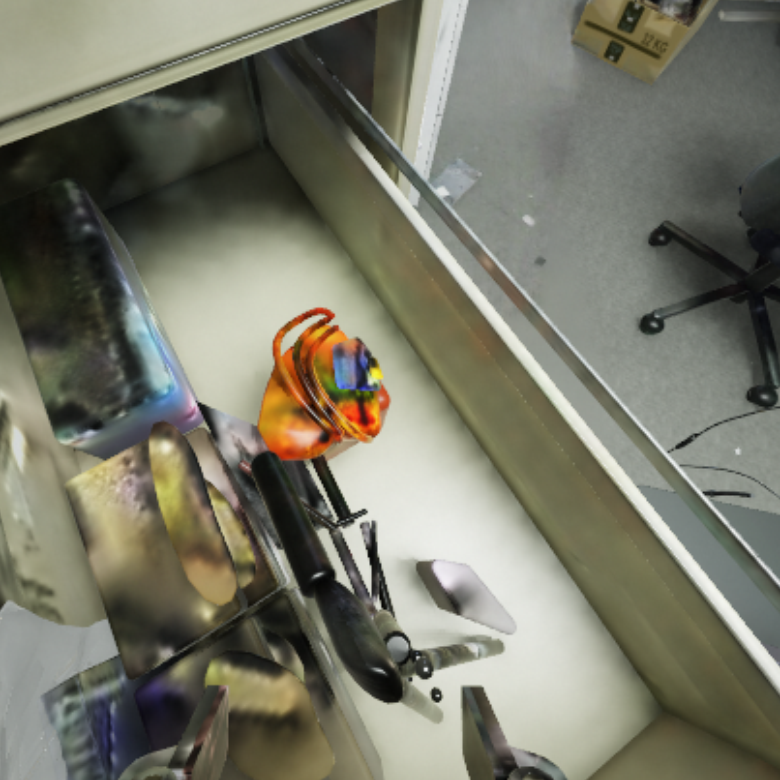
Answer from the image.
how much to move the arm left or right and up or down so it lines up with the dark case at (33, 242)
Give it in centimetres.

25.3 to the left; 22.2 up

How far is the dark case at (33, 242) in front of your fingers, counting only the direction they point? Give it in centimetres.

19.8

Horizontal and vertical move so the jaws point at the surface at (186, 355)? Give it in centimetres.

15.6 to the left; 13.8 up

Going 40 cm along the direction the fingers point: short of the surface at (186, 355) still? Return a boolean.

false

